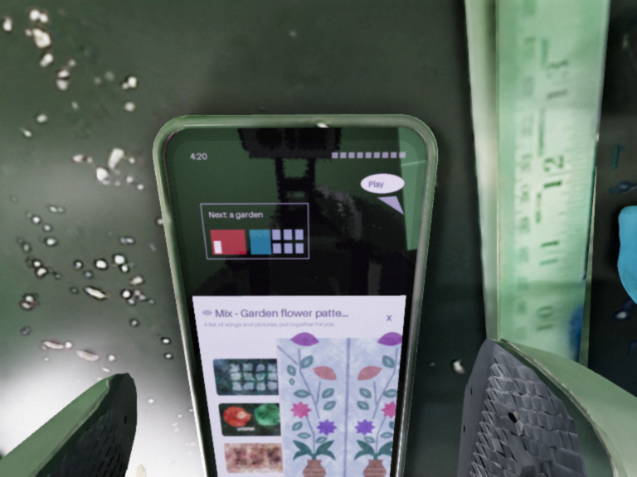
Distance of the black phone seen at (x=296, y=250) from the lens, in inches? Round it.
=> 3in
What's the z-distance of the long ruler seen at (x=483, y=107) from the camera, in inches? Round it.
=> 3in
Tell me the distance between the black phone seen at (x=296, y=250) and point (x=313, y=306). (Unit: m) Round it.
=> 0.02m
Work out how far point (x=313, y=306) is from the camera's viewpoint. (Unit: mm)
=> 74mm
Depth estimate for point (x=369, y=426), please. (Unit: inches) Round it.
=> 3in
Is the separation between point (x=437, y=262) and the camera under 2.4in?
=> no
